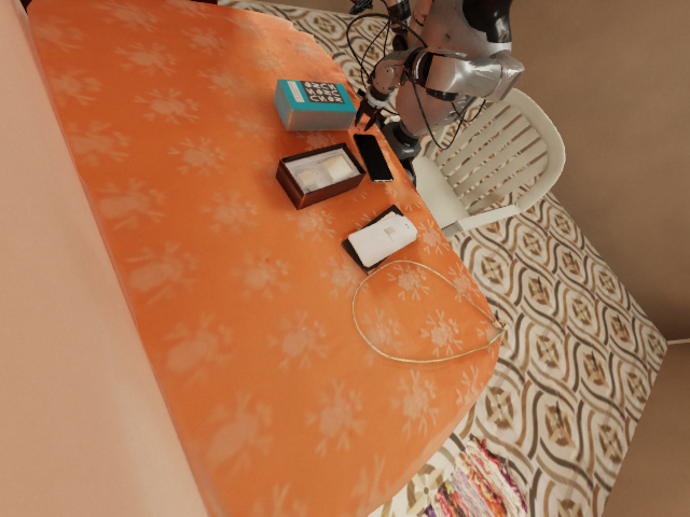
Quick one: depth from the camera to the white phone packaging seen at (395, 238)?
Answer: Roughly 26.0 inches.
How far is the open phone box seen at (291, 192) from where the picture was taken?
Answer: Roughly 23.6 inches.
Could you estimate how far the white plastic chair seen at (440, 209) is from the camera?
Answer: Roughly 51.2 inches.
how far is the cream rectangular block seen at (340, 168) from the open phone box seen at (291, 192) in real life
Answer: Roughly 5.3 inches.
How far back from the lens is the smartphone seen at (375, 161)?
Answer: Roughly 30.1 inches.
